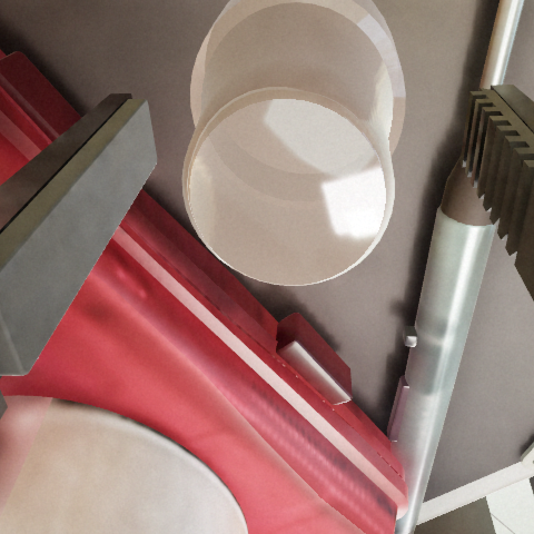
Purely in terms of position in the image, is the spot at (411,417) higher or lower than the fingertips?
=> lower
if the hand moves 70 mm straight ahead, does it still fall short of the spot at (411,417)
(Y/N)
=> N
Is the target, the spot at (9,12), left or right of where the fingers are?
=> left
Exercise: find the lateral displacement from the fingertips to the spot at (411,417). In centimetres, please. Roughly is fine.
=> 3 right
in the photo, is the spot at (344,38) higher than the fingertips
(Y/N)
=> Y
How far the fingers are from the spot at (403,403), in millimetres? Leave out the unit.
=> 110
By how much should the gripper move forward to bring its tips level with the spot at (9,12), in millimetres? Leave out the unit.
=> 45
